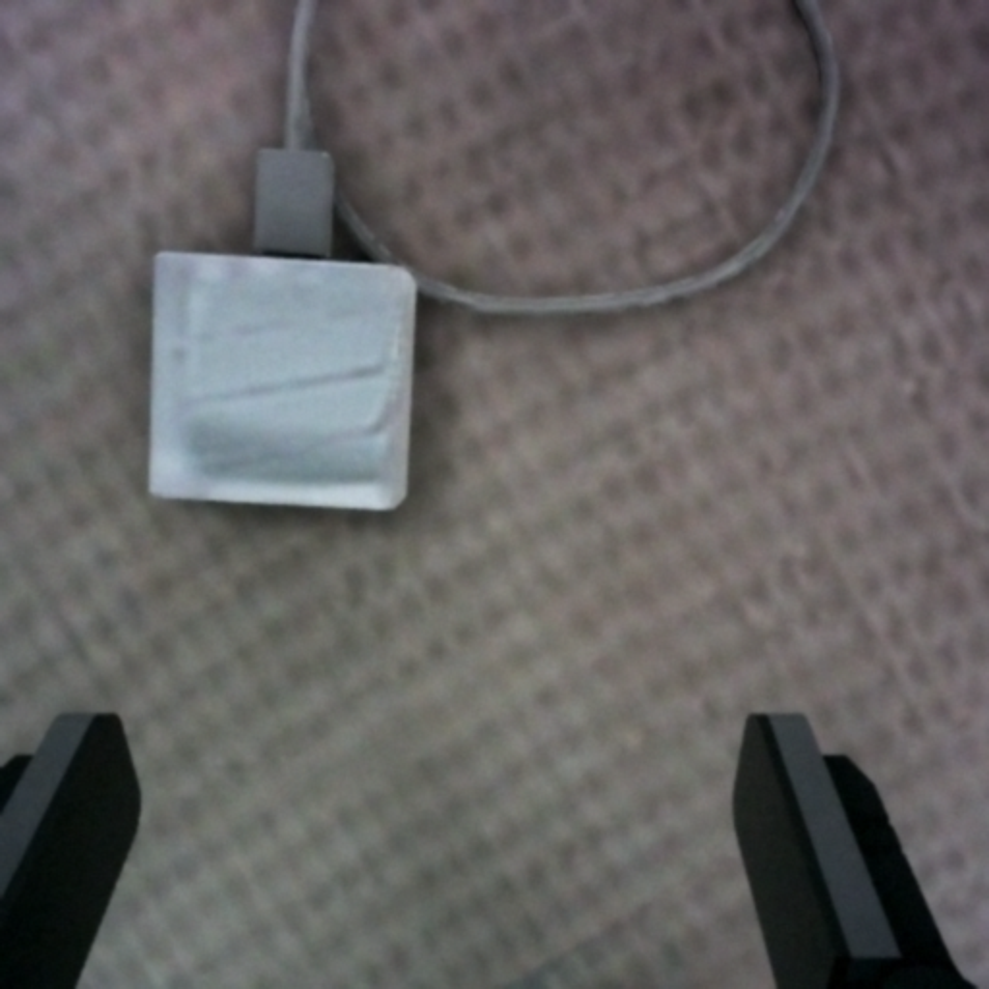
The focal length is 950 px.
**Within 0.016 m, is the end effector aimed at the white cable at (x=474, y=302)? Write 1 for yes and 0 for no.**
0

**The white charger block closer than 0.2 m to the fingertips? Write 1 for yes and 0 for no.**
1

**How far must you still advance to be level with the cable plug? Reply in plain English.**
0.103 m along the approach axis.

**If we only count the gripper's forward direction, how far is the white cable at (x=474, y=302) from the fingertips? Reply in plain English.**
0.104 m more.

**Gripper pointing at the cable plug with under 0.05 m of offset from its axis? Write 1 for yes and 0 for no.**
0

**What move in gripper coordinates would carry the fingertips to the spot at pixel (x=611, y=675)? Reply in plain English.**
It's 0.036 m right, 0.053 m down and 0.070 m forward.

